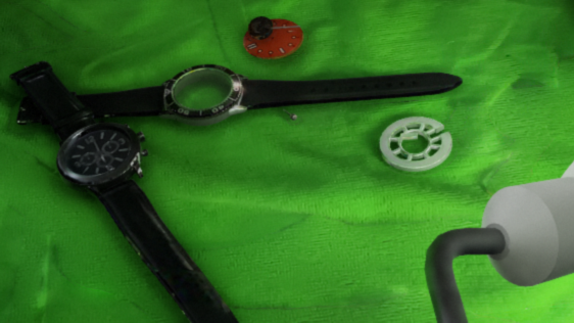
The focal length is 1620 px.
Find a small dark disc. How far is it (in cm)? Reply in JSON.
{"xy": [260, 26], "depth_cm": 91.4}
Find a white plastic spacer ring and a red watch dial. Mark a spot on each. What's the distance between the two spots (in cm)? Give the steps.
White plastic spacer ring: pixel (388, 131), depth ≈ 84.4 cm
Red watch dial: pixel (294, 37), depth ≈ 91.0 cm
Difference in the image plane ≈ 6.9 cm
Depth difference = 91.0 − 84.4 = 6.6 cm
Straight-line distance = √(difference in the image plane² + depth difference²) = √(6.9² + 6.6²) = 9.5 cm
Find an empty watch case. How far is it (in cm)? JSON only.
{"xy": [199, 102], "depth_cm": 86.5}
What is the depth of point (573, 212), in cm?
60.6
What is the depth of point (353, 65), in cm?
89.2
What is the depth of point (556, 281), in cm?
76.2
